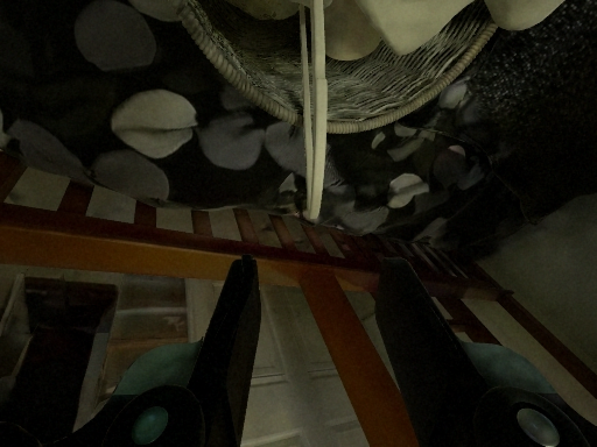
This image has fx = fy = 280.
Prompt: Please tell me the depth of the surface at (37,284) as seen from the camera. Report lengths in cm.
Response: 138.6 centimeters

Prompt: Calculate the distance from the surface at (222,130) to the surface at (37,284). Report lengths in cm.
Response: 155.3 centimeters

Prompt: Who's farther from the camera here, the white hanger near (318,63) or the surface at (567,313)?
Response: the surface at (567,313)

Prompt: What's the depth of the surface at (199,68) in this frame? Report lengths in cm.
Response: 39.7 centimeters

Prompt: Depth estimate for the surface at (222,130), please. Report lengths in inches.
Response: 17.6 inches

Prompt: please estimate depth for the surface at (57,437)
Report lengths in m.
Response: 1.228 meters

